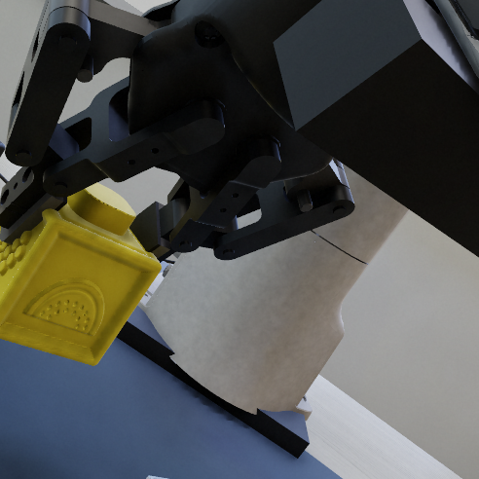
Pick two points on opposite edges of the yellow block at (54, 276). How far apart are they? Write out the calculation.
Physical size ≈ 7.1 cm
Endpoints: (11, 342), (112, 190)
Size in pixels = √((112 − 11)² + (342 − 190)²) = 182 px
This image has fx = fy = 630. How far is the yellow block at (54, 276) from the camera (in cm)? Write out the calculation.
Distance from the camera = focal length × physical size / size in pixels = 630 × 7.1 / 182 = 24.6 cm
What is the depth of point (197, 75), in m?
0.18
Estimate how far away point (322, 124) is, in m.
0.11
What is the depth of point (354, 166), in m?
0.12
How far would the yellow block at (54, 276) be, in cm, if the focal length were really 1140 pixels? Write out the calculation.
Distance from the camera = focal length × physical size / size in pixels = 1140 × 7.1 / 182 = 44.5 cm
